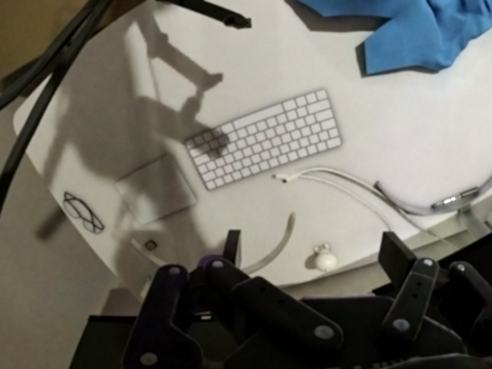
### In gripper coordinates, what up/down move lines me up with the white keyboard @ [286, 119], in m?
The up/down offset of the white keyboard @ [286, 119] from the tool axis, in the gripper frame, is 0.068 m up.

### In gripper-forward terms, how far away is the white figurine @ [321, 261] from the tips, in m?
Approx. 0.358 m.

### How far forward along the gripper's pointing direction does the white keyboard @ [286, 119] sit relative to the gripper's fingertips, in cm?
33.6 cm or so.

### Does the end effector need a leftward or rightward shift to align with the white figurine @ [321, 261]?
For the white figurine @ [321, 261], it's right.

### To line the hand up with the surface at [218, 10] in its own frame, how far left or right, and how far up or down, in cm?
The sideways and vertical offset from the gripper's axis to the surface at [218, 10] is 8.4 cm to the left and 20.6 cm up.

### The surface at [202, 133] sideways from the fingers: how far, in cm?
14.6 cm to the left, roughly.

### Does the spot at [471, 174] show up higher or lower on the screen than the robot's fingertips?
The spot at [471, 174] is higher in the photo.

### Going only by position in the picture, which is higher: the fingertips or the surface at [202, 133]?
The surface at [202, 133] is higher in the picture.

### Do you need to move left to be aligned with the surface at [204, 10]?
yes

